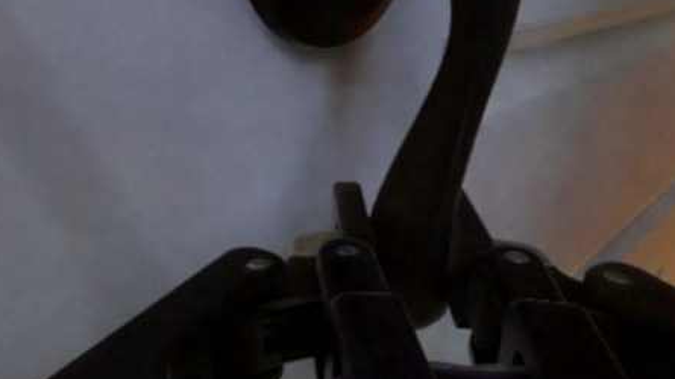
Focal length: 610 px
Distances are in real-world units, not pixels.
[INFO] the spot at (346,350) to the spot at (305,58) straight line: 10.1 cm
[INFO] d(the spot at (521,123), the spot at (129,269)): 22.3 cm
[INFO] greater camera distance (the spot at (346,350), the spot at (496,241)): the spot at (496,241)
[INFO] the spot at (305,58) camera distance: 17.1 cm
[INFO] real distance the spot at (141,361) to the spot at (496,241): 8.6 cm
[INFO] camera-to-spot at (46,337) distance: 13.8 cm
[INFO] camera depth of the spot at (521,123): 31.2 cm
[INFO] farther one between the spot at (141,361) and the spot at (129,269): the spot at (129,269)
